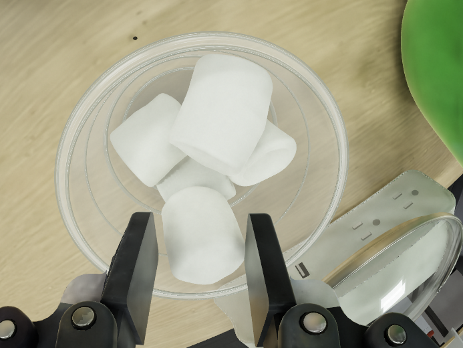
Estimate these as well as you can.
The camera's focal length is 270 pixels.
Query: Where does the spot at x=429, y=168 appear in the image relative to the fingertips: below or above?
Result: above
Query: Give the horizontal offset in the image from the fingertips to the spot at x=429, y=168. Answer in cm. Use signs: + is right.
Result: 19.7
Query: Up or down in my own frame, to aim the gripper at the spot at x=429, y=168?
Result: down
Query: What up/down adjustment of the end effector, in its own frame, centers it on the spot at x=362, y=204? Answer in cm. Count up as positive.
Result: -3.4
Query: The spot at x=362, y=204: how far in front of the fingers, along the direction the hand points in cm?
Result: 6.9
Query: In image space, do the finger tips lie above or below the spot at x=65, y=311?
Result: above
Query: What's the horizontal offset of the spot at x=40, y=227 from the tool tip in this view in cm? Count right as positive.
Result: -9.8
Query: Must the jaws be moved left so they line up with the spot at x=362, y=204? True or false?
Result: false
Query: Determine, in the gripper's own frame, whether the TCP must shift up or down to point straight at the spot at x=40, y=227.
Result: down
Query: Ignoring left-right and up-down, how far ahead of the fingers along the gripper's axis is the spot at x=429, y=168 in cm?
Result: 9.2
